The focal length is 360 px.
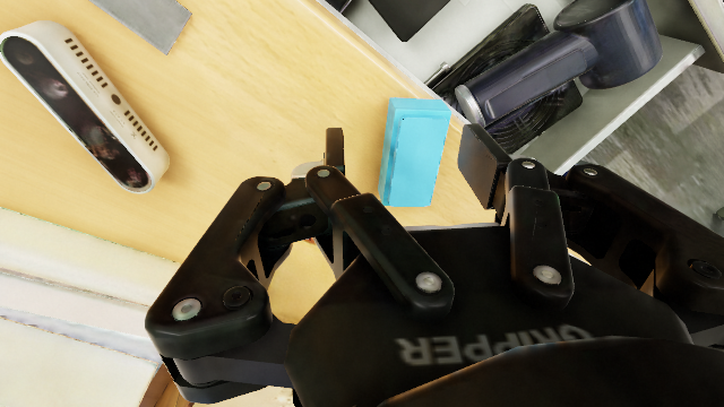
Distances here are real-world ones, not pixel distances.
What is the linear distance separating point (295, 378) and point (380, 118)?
0.571 feet

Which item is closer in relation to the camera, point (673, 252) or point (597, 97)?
point (673, 252)

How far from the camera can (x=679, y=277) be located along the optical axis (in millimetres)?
83

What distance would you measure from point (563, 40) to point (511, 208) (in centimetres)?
28.3

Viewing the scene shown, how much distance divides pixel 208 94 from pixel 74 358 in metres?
0.169

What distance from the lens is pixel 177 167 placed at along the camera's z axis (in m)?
0.222

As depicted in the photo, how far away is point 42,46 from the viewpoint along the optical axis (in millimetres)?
154

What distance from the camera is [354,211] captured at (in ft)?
0.306

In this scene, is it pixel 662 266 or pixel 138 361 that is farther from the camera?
pixel 138 361

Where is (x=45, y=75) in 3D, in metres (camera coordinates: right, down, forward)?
(-0.139, -0.057, 0.160)

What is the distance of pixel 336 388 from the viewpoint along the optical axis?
63 millimetres

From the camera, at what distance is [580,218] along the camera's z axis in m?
0.123

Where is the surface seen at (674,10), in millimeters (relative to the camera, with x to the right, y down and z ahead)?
(258, -159, 300)

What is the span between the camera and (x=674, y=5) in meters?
0.294

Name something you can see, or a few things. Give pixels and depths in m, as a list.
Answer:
- blue block (397, 178): 0.215 m

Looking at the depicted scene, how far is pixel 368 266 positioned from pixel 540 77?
0.997 ft

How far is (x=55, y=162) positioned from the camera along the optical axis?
0.693 ft

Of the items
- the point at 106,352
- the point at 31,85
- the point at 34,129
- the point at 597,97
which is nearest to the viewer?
the point at 31,85
